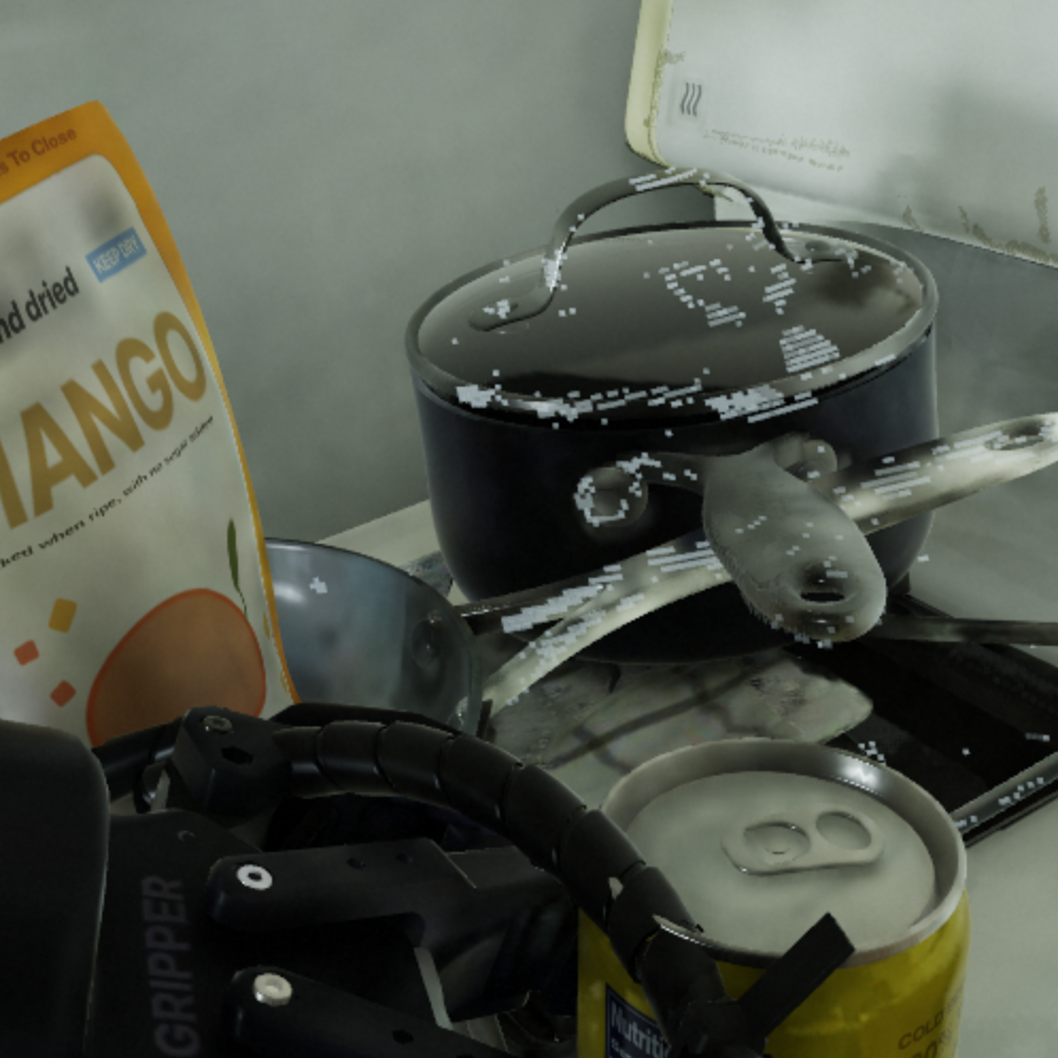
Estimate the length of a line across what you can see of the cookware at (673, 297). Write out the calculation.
True span ≈ 16.8 cm
Endpoints: (403, 336), (921, 262)
Apparent span = √((921 − 403)² + (336 − 262)²) = 523 px
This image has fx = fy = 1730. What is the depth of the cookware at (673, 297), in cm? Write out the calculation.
Depth = focal length × true span ÷ apparent span = 1730 × 16.8 ÷ 523 = 55.6 cm
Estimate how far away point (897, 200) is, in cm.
59.0
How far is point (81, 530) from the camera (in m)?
0.372
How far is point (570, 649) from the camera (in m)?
0.446
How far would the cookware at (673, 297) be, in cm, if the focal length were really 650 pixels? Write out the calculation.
Depth = focal length × true span ÷ apparent span = 650 × 16.8 ÷ 523 = 20.9 cm
